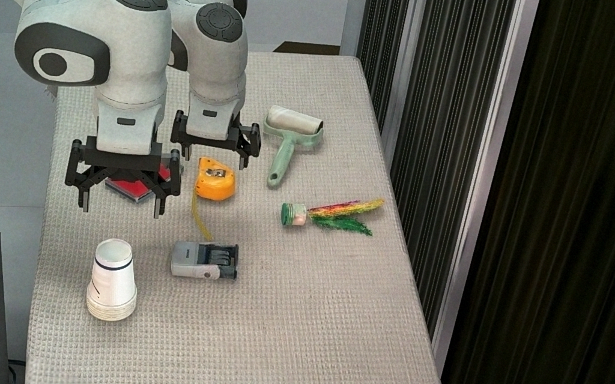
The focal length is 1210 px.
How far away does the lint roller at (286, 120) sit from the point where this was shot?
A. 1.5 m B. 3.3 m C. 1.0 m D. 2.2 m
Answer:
D
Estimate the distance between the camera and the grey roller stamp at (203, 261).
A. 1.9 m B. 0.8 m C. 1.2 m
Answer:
A
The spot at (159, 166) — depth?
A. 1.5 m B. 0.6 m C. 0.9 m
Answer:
A
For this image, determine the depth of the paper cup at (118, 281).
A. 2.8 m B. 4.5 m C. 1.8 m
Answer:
C
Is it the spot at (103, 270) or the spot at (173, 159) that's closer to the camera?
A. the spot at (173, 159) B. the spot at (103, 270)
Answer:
A
